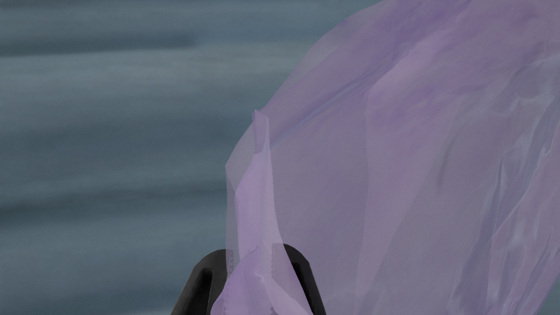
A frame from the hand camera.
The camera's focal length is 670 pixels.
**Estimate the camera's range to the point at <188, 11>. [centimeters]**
I'd say 63.7 centimeters.

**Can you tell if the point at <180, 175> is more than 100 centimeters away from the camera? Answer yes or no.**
No.

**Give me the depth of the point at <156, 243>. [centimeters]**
59.9 centimeters from the camera.

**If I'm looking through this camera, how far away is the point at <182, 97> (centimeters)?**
Roughly 56.8 centimeters from the viewpoint.

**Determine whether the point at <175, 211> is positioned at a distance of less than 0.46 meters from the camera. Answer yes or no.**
No.

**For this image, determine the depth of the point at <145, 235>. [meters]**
That's 0.606 meters.

